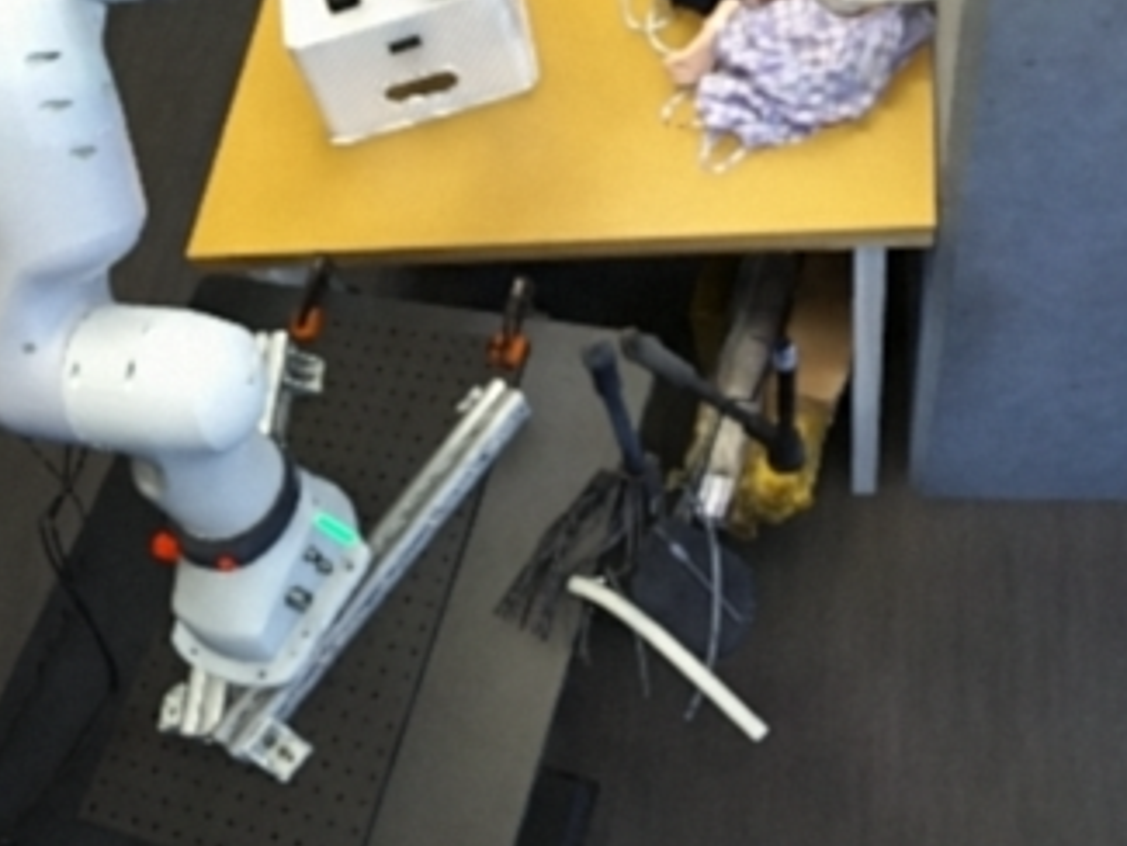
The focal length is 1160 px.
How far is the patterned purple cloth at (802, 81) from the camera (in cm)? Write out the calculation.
Actual size ~ 15.0 cm
Opposite edges: (775, 4), (820, 128)
Apparent size = sqrt((820 - 775)**2 + (128 - 4)**2) = 132 px
Distance from the camera = focal length * actual size / apparent size = 1160 * 15.0 / 132 = 131.8 cm
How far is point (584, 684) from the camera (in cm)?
187.7
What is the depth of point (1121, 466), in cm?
169.9
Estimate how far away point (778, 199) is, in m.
1.309
